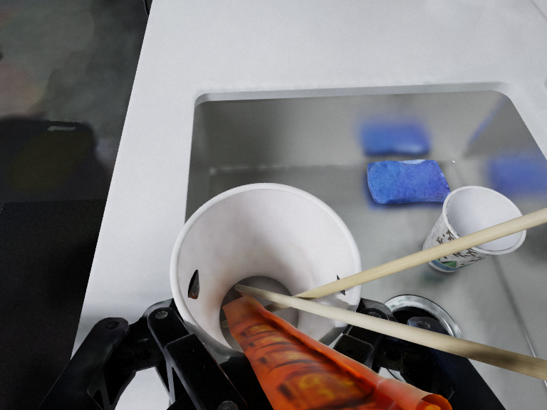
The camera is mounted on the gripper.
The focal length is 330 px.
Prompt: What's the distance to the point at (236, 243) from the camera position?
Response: Approx. 213 millimeters.

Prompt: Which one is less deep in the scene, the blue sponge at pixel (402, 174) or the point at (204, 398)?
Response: The point at (204, 398).

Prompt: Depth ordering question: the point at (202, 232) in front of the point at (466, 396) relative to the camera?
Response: Nope.

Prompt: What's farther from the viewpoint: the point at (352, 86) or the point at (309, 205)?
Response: The point at (352, 86).

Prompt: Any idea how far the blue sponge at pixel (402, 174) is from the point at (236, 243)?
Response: Approx. 405 millimeters.

